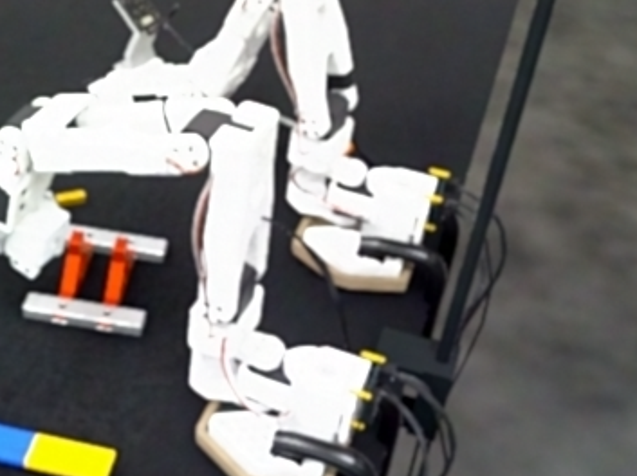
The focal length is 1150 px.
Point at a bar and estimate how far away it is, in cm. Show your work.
Location: (89, 312)
Endpoints: (25, 304), (144, 324)
Span in pixels = √((144 - 25)² + (324 - 304)²) = 121 px
Physical span ≈ 9.7 cm
Depth = focal length · physical span / span in pixels = 1150 · 9.7 / 121 = 92.2 cm
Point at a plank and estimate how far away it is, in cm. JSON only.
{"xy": [55, 451], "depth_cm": 80.1}
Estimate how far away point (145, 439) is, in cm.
83.9
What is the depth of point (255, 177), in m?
0.709
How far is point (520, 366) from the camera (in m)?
1.997
